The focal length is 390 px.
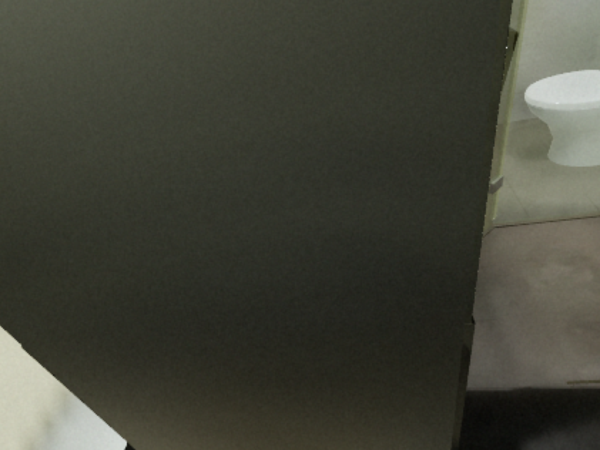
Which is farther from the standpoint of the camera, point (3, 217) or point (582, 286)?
point (582, 286)

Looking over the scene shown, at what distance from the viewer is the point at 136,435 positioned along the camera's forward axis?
1.20 meters

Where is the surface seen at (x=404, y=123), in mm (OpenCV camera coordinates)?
(125, -125, 504)

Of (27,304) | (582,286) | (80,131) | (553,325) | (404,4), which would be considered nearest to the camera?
(404,4)

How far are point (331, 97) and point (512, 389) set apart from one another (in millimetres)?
1396

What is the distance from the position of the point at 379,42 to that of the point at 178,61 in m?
0.23

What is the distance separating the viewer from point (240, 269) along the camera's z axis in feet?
2.25

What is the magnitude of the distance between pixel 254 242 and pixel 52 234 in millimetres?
363

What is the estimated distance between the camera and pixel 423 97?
0.48 metres

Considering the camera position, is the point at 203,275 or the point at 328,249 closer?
the point at 328,249

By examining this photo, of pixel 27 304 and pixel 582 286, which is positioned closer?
pixel 27 304

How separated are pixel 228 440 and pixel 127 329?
580mm

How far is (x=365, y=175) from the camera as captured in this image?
1.817ft

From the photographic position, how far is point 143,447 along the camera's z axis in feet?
4.16

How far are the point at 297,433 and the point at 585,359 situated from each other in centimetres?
110.1

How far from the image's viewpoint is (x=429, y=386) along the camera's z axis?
34.84 inches

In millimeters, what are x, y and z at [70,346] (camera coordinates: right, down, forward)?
(-559, 296, 889)

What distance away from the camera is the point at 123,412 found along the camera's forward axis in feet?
3.61

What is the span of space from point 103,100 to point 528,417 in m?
1.55

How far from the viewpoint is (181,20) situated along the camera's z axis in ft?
1.44

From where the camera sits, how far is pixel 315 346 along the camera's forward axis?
81.8cm

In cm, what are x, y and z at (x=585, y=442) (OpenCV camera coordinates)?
(88.3, 68.4, 126.7)

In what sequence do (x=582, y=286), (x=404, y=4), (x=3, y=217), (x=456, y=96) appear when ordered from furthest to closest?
(x=582, y=286), (x=3, y=217), (x=456, y=96), (x=404, y=4)
